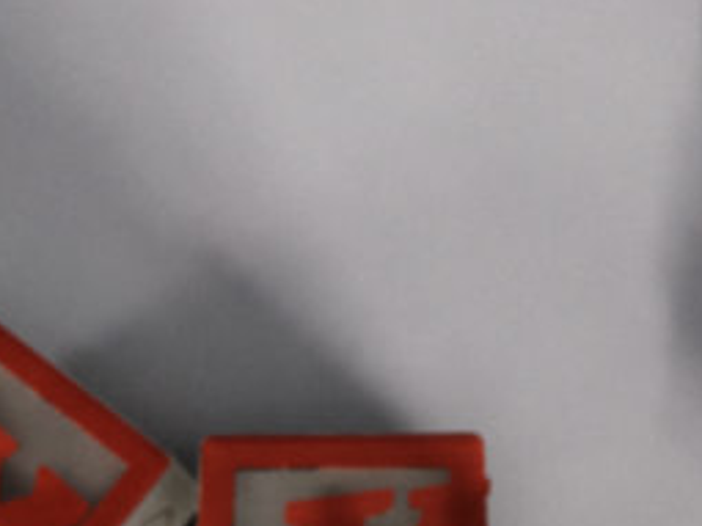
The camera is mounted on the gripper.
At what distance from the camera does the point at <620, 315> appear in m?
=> about 0.151 m
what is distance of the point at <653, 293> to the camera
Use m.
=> about 0.152 m
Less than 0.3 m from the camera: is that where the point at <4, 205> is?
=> yes
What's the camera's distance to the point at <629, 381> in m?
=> about 0.148 m
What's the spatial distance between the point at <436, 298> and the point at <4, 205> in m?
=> about 0.063 m
